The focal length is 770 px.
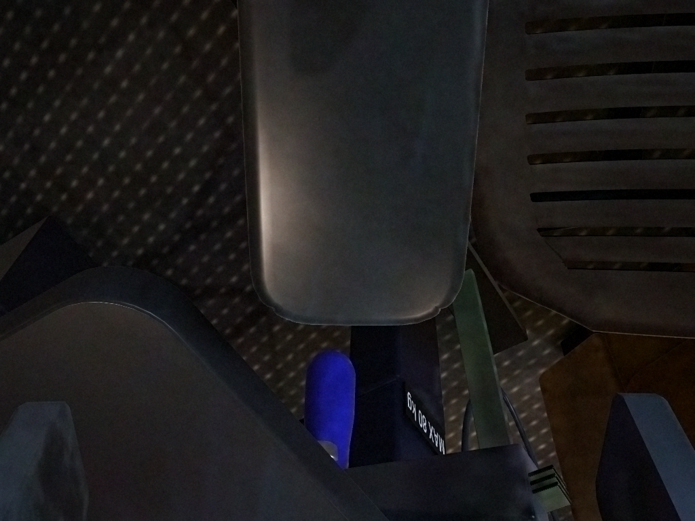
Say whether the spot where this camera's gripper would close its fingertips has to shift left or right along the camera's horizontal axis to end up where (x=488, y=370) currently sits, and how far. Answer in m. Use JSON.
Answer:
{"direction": "right", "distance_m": 0.069}

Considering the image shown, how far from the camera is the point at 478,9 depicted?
0.15 m

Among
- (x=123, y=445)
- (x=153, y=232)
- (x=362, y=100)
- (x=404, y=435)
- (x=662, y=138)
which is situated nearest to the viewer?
(x=362, y=100)

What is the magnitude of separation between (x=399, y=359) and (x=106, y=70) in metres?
0.53

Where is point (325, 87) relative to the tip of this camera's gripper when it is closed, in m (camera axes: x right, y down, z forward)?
(-0.004, -0.059, 0.042)

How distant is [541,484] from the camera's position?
0.31 m

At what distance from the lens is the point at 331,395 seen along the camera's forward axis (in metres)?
0.38

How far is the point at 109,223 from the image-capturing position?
3.227ft

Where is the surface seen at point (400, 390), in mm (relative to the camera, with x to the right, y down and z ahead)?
(39, 94, 559)

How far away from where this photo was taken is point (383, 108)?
0.16 meters

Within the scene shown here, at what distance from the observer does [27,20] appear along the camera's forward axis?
0.86 m

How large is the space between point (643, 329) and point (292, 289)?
400 mm

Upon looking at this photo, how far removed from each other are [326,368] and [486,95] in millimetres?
171

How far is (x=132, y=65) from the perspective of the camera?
2.869ft

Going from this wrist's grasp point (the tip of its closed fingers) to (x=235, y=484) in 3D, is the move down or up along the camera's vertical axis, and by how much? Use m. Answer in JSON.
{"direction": "down", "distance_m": 0.044}

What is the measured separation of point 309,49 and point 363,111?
1.7 centimetres

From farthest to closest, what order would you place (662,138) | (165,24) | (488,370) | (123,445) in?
1. (165,24)
2. (662,138)
3. (488,370)
4. (123,445)

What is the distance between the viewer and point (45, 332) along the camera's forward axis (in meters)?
0.20

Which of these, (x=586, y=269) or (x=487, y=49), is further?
(x=586, y=269)

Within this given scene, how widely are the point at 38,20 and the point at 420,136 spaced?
0.82 m

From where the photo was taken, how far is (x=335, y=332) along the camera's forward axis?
1.06 metres

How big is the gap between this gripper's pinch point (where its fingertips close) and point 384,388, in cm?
45.2

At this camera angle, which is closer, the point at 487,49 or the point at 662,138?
the point at 487,49

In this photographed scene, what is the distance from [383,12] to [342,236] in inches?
1.99

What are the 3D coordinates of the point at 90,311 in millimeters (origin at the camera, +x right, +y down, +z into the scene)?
(-65, 13, 196)

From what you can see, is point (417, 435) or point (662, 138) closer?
point (662, 138)

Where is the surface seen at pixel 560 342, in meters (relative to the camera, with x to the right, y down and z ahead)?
(0.292, 0.113, 1.054)
